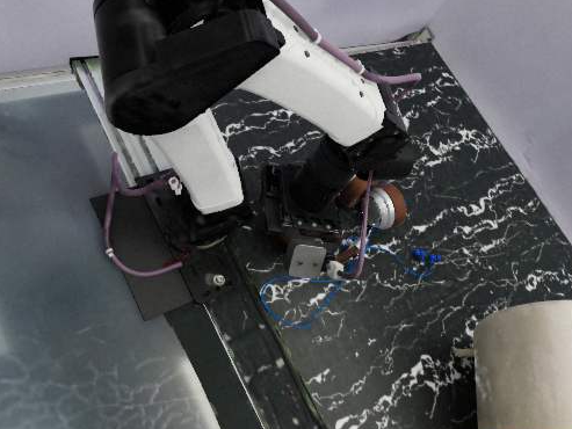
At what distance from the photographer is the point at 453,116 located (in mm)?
1050

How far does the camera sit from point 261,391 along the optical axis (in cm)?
62.4

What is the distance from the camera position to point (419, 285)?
80.5 cm

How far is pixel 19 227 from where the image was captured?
0.586 metres

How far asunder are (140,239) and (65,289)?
112mm

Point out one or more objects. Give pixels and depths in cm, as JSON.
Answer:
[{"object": "large white drum-shaped container", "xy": [549, 372], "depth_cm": 57.5}]

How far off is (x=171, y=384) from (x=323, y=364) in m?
0.212

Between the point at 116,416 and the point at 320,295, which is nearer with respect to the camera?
the point at 116,416

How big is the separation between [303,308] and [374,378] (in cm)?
14.2

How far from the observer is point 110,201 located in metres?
0.613

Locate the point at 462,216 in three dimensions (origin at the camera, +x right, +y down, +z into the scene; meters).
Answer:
(0.335, 0.003, 0.923)

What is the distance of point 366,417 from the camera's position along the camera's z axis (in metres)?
0.664

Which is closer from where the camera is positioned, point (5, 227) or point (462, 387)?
point (5, 227)

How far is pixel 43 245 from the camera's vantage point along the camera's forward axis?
0.589m

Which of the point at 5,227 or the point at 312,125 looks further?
the point at 312,125

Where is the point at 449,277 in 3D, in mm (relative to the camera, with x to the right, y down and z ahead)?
(283, 109, 841)

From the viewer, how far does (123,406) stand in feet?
1.799

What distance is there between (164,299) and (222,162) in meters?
0.238
